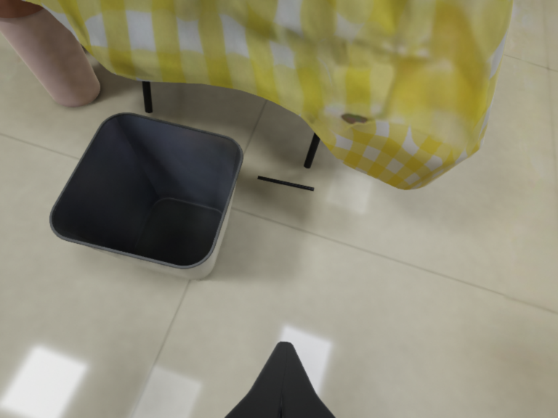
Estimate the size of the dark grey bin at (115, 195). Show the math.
True size ≈ 24.5 cm
Opposite edges: (71, 173), (229, 213)
Size in pixels = √((229 − 71)² + (213 − 173)²) = 163 px
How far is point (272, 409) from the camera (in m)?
0.066
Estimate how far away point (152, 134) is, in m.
0.577
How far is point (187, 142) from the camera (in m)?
0.575
